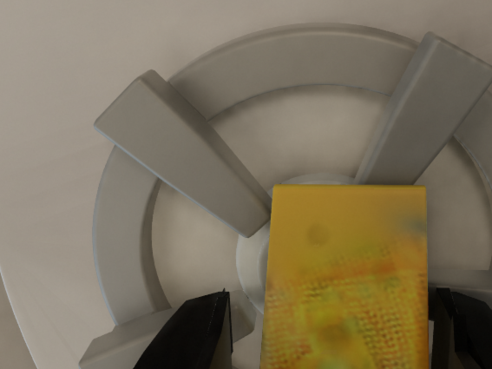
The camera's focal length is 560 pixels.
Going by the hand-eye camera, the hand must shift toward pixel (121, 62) up.
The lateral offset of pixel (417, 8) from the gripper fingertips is 22mm right.
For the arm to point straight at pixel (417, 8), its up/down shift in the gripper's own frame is 79mm up.
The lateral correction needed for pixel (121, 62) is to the left.
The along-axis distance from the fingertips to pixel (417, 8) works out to 25mm.
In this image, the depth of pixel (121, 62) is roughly 150mm.
